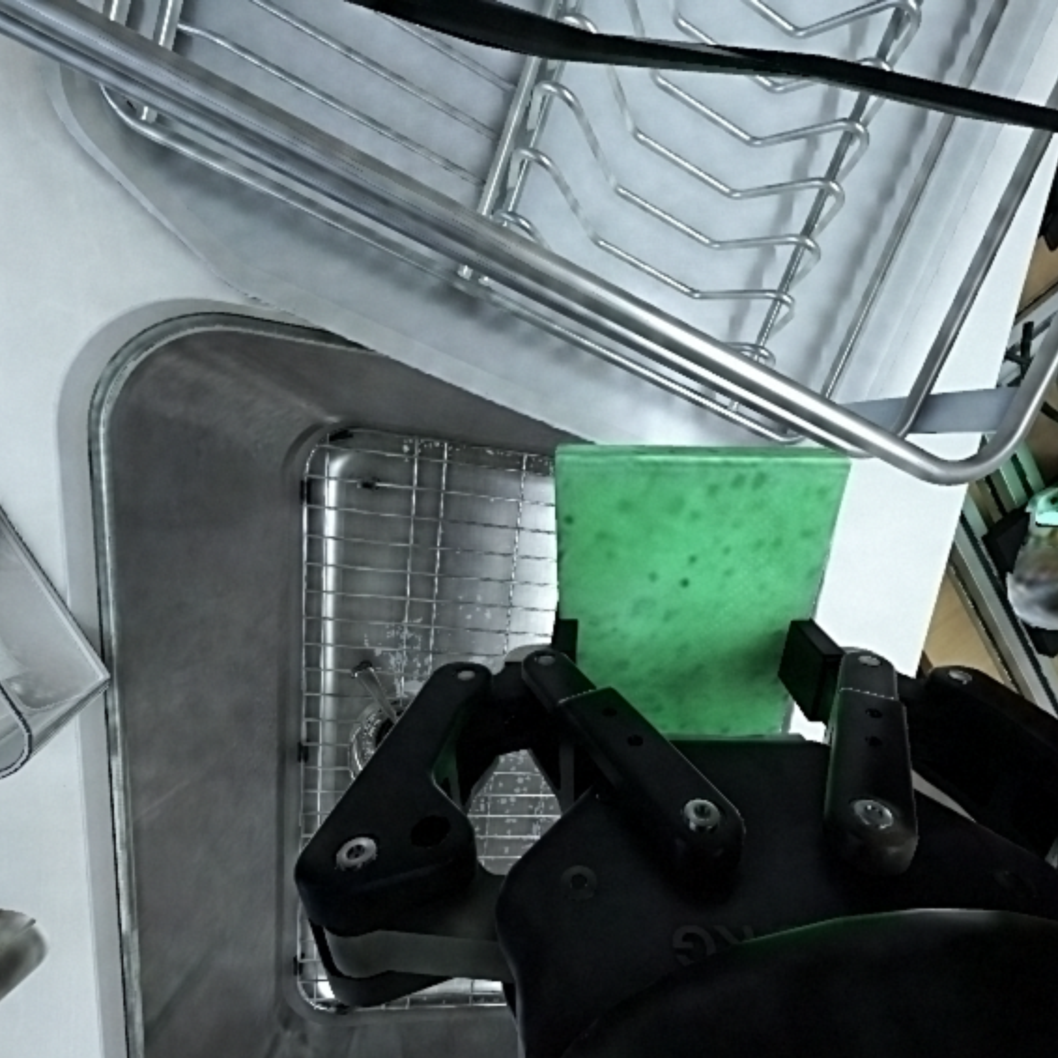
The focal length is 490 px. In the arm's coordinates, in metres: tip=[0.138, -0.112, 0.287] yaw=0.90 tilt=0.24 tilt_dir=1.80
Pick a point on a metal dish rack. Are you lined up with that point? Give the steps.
Metal dish rack: pixel (432, 214)
Where the gripper would land: (560, 529)
Error right in the image ≈ -0.073 m
Error up in the image ≈ 0.114 m
Image right, in the arm's axes = (cos(yaw), sin(yaw)) = (cos(0.90), sin(0.90)) = (0.622, 0.783)
Image up, in the arm's axes = (-sin(yaw), cos(yaw)) = (-0.783, 0.622)
Move = error right × image right + error up × image up = -0.073 × (0.622, 0.783) + 0.114 × (-0.783, 0.622) = (-0.135, 0.014) m
Target = tip + move = (0.138, -0.112) + (-0.135, 0.014) = (0.003, -0.098) m
Length of the move = √((-0.135)² + 0.014²) = 0.136 m
Lined up (within 0.02 m)? 0.136 ≥ 0.02, so no
